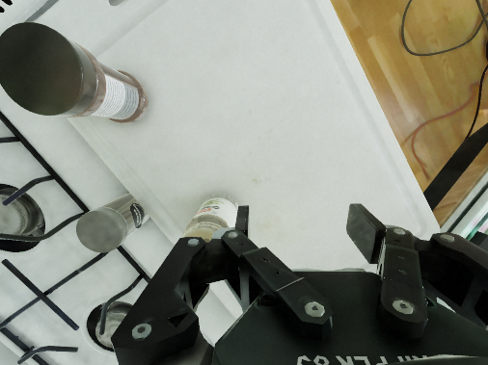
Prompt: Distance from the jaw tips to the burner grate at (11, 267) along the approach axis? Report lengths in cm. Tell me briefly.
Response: 10.2 centimetres.

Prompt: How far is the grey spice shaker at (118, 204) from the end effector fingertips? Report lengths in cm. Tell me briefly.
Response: About 19.9 centimetres from the grey spice shaker at (118, 204).

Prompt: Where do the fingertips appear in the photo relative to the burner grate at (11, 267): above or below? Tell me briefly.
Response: The fingertips appear above the burner grate at (11, 267) in the photo.

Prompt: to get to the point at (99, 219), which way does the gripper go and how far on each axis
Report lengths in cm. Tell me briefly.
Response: 17.7 centimetres left, 3.5 centimetres down and 5.9 centimetres forward, gripper frame.

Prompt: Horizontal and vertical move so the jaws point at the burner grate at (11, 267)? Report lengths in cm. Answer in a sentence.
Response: Shift it 33.6 centimetres left and 12.6 centimetres down.

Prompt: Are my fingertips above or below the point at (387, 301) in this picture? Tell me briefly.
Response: The fingertips appear above the point at (387, 301) in the picture.

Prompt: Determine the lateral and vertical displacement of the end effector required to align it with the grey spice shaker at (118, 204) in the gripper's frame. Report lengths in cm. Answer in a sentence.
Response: To center the grey spice shaker at (118, 204) on the tool axis, the gripper moves 17.4 centimetres left and 3.3 centimetres down.

